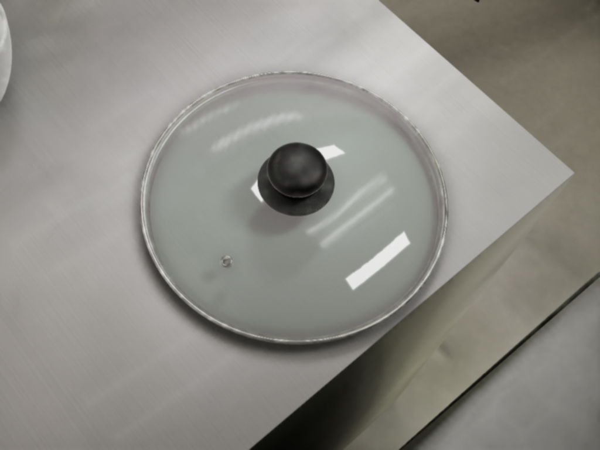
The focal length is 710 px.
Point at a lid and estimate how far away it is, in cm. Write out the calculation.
Position in the image: (286, 193)
Endpoints: (139, 207), (448, 207)
Size in the image = 448 - 139 = 309 px
Real size ≈ 24.6 cm
Depth = focal length · real size / size in the image = 710 · 24.6 / 309 = 56.5 cm
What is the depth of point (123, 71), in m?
0.630
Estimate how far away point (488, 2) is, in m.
1.924
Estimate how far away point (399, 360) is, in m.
0.779
